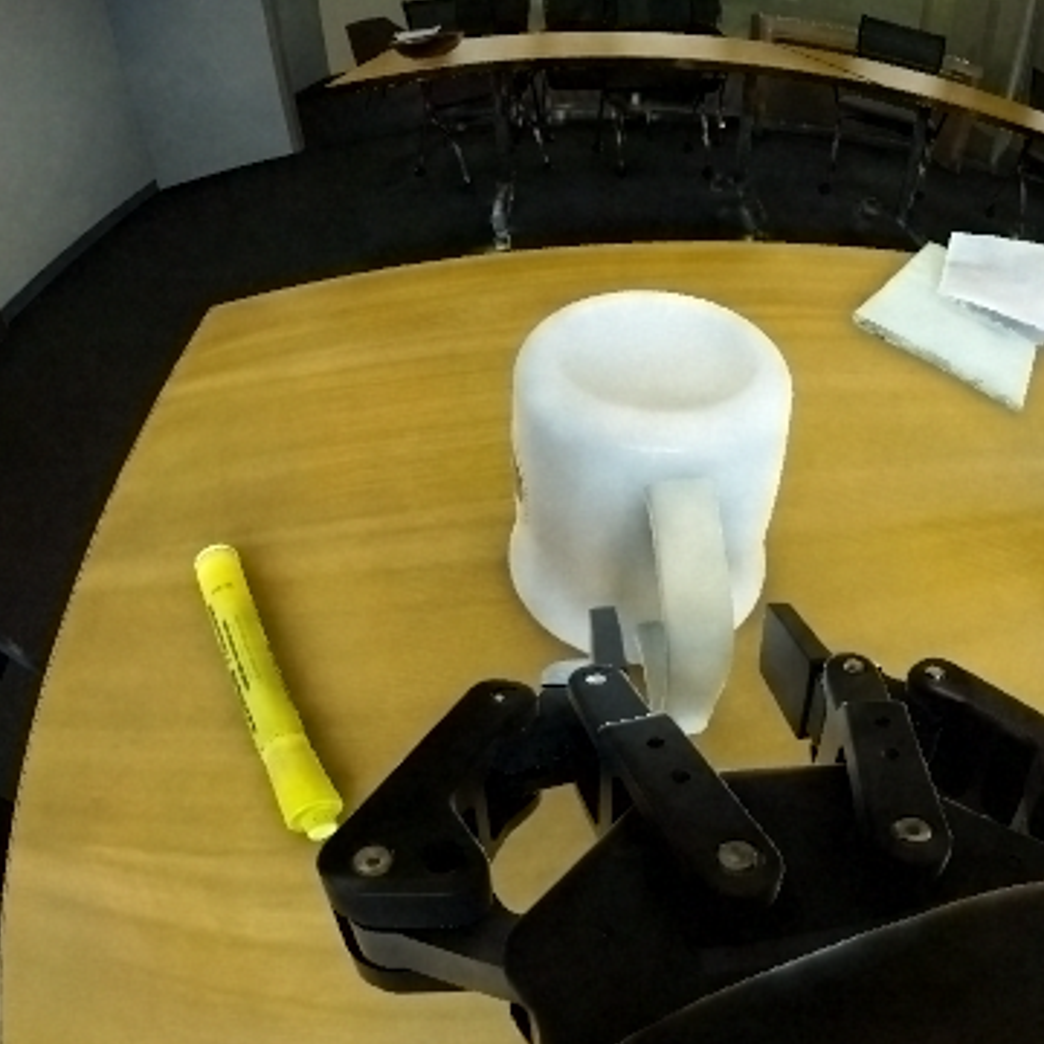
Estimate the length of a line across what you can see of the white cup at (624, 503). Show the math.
Physical span ≈ 7.6 cm
Opposite edges: (513, 485), (767, 527)
Apparent span = √((767 - 513)² + (527 - 485)²) = 257 px
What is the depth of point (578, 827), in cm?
16.9
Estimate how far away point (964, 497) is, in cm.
24.6
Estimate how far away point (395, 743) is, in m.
0.18
